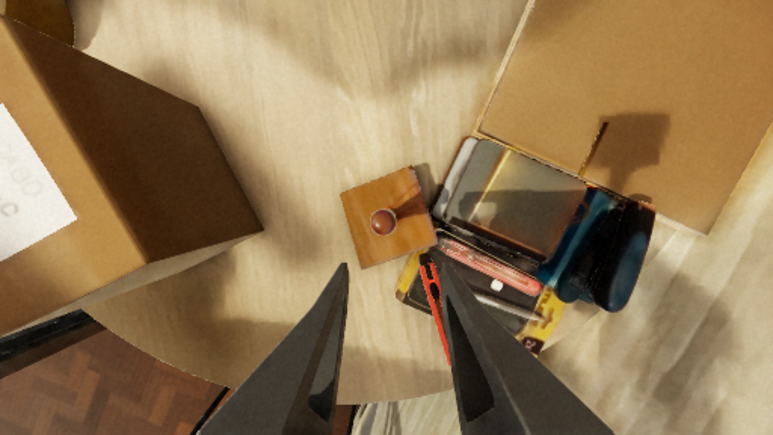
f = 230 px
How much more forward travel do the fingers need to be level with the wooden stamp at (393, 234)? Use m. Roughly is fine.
About 0.09 m.
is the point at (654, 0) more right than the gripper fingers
Yes.
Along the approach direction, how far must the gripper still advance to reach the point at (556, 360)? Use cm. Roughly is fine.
About 3 cm.
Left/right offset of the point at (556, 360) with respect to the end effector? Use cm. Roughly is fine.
Right 23 cm.
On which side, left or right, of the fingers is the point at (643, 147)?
Right.
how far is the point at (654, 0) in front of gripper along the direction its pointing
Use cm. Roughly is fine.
About 21 cm.
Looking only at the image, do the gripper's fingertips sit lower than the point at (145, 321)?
No.
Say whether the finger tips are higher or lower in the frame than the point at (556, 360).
Higher.
